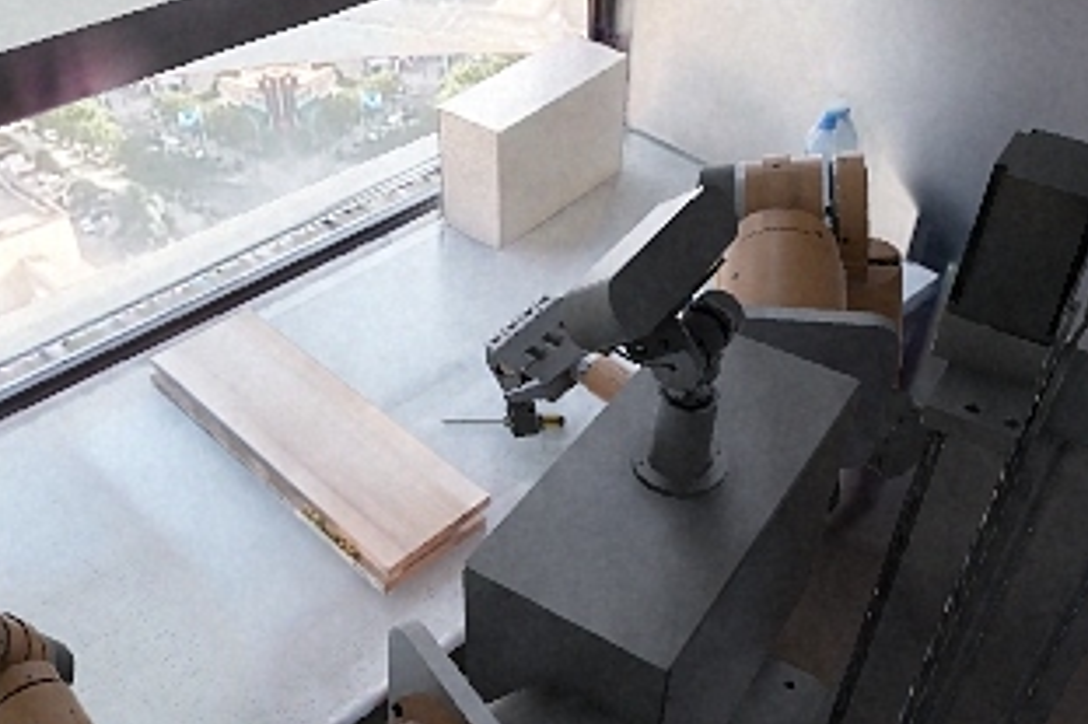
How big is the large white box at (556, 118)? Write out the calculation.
True size ~ 39.9 cm
Endpoints: (440, 196), (625, 73)
Size in pixels = sqrt((625 - 440)**2 + (196 - 73)**2) = 222 px
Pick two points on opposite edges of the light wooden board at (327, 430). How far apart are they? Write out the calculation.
True size ~ 18.3 cm
Endpoints: (273, 494), (359, 394)
Size in pixels = sqrt((359 - 273)**2 + (494 - 394)**2) = 132 px
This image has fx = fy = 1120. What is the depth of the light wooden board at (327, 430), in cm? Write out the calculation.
Depth = focal length * true size / size in pixels = 1120 * 18.3 / 132 = 155.3 cm
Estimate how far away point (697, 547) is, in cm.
77.2
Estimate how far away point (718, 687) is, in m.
0.868
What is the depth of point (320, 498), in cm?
142.2
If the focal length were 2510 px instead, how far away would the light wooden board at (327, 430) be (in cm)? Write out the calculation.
Depth = focal length * true size / size in pixels = 2510 * 18.3 / 132 = 348.0 cm
